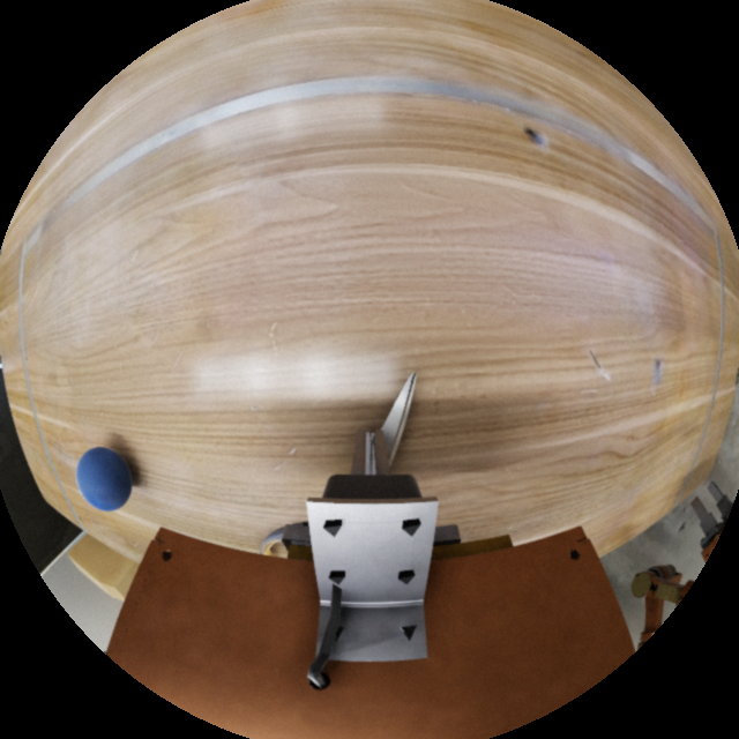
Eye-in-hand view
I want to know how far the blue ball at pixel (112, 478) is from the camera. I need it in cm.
About 13.0 cm from the camera.
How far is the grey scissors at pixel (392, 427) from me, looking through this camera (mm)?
Around 146 mm.
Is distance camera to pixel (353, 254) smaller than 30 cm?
yes
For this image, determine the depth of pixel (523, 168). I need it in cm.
Somewhere near 11.9 cm.
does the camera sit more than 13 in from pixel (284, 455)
no
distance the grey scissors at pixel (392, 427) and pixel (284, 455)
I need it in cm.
Straight line: 7.1 cm.
